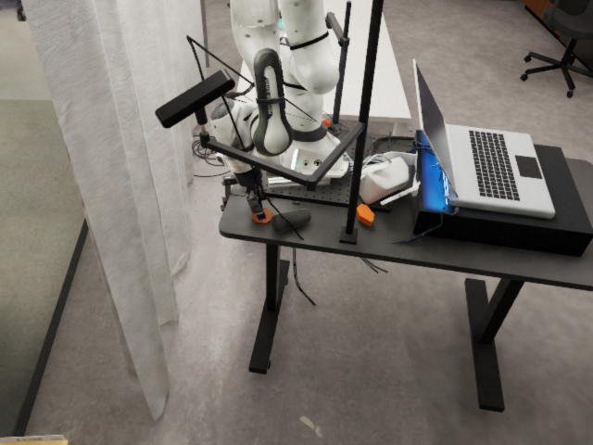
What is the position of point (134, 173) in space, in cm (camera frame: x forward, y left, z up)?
(165.7, 51.9, 15.6)

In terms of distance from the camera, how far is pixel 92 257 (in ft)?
8.260

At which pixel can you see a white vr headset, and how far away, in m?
(394, 163), 1.575 m

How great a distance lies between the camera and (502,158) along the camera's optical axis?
159.7 centimetres

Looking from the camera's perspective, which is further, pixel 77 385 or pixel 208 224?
pixel 208 224

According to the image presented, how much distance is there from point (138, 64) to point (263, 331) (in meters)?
1.130

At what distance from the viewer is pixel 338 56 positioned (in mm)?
2602

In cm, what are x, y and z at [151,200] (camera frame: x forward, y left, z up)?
(175.5, 49.3, 7.4)

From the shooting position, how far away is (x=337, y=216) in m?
1.553

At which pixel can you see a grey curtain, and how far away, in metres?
(95, 113), 1.122 metres

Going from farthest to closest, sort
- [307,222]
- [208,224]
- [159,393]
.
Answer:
[208,224], [159,393], [307,222]

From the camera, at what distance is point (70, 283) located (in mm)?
2389

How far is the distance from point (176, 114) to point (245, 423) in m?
1.336

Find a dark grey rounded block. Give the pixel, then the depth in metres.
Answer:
(300,220), 1.482 metres

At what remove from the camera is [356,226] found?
1525 millimetres

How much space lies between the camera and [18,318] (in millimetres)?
2240

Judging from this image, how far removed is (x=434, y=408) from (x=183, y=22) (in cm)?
233.8

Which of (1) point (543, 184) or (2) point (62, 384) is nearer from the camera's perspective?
(1) point (543, 184)

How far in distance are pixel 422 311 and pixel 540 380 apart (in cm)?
55.4

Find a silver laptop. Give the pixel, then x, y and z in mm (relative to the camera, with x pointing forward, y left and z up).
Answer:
(516, 188), at (1495, -638, 98)

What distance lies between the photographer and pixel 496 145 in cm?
165.1
